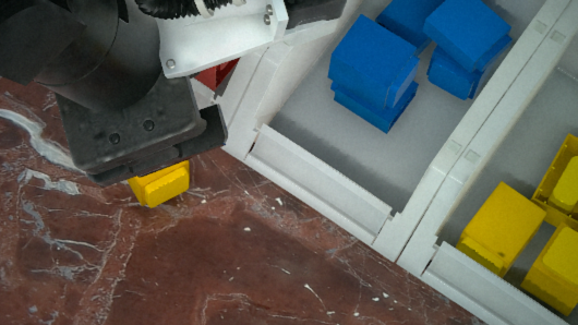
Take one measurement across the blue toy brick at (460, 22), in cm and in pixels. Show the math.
Physical size ≈ 4.5 cm
Opposite edges: (440, 5), (498, 56)
Apparent size = √((498 − 440)² + (56 − 5)²) = 77 px
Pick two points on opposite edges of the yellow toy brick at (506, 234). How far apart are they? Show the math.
Physical size ≈ 3.2 cm
Opposite edges: (477, 212), (524, 247)
Apparent size = √((524 − 477)² + (247 − 212)²) = 59 px
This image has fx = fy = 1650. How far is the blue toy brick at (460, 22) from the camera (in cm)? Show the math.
Distance = focal length × physical size / apparent size = 1650 × 4.5 / 77 = 96.4 cm
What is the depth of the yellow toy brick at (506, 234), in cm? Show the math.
Distance = focal length × physical size / apparent size = 1650 × 3.2 / 59 = 89.5 cm
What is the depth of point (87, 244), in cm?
95.5
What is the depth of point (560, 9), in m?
0.925
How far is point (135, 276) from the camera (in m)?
0.949
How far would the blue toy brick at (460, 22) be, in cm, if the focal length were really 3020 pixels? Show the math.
Distance = focal length × physical size / apparent size = 3020 × 4.5 / 77 = 176.5 cm
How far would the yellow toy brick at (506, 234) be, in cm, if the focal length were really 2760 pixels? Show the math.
Distance = focal length × physical size / apparent size = 2760 × 3.2 / 59 = 149.7 cm
